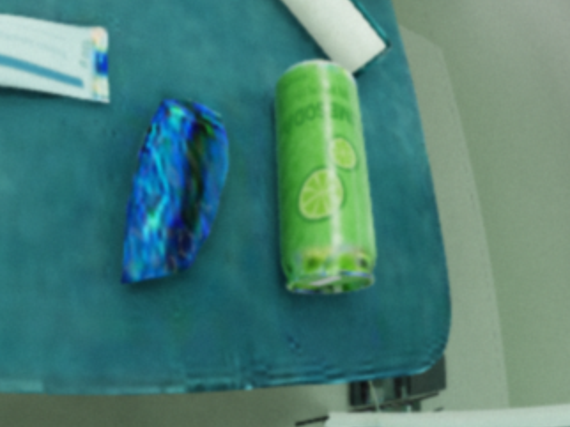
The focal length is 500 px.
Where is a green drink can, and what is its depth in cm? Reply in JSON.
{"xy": [344, 250], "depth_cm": 27.2}
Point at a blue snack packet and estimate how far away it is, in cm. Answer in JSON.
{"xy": [158, 238], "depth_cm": 25.2}
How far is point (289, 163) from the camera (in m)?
0.300
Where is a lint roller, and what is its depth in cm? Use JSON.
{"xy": [338, 11], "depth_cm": 37.2}
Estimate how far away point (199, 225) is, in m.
0.264
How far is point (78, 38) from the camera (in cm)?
27.3
